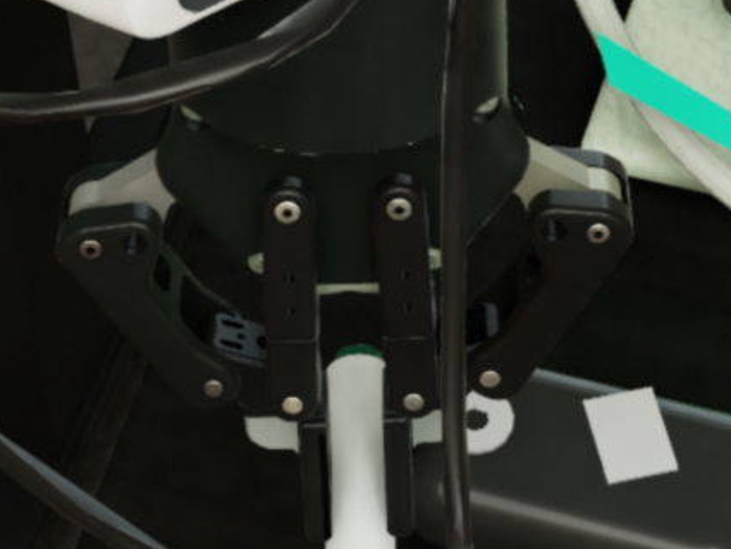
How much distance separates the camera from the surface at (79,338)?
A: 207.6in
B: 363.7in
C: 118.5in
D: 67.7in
D
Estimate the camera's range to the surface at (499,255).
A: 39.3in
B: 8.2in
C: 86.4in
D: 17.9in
A
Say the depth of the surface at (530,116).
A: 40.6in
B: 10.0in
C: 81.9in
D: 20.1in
A
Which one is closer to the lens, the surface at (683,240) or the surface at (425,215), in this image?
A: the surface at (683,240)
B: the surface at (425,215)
B
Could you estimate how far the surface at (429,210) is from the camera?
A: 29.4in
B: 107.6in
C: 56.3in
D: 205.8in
A
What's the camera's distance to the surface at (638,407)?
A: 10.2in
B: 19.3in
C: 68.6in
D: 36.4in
D
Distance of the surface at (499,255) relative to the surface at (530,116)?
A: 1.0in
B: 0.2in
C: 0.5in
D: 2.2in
D
